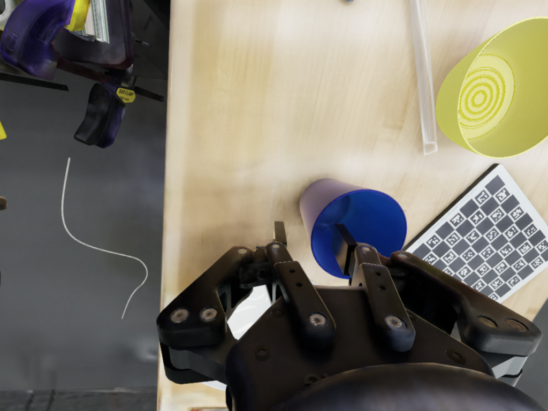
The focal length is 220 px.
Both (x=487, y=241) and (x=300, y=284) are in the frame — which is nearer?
(x=300, y=284)

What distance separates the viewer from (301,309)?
78 mm

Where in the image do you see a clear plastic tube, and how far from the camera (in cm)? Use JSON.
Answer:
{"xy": [421, 56], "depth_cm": 22.8}

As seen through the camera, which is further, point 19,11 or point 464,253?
point 464,253

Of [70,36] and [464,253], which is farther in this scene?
[464,253]

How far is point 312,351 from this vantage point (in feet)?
0.23

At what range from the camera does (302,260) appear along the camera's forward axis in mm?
301

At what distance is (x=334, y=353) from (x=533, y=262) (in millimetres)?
449

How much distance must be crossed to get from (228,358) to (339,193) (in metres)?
0.14

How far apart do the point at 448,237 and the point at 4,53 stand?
50.2cm

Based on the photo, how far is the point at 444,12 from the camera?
0.22 meters

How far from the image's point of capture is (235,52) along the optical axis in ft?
0.72

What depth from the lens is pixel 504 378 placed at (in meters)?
0.08

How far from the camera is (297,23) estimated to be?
0.707ft

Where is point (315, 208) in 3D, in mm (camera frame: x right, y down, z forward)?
(36, 3, 195)

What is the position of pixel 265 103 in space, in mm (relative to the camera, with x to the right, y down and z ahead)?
(-9, -108, 235)

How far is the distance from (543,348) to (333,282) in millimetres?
547

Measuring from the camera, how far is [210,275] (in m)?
0.10
